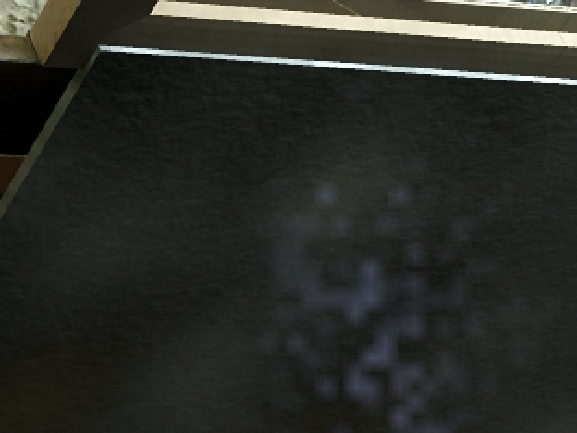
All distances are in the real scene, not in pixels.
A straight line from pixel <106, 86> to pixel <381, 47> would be 18 cm long.
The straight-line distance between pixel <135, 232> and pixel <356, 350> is 24 cm.
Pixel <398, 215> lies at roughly 267 cm from the camera.
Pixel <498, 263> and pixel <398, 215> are 11 cm apart.
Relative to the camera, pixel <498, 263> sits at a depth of 275 cm.
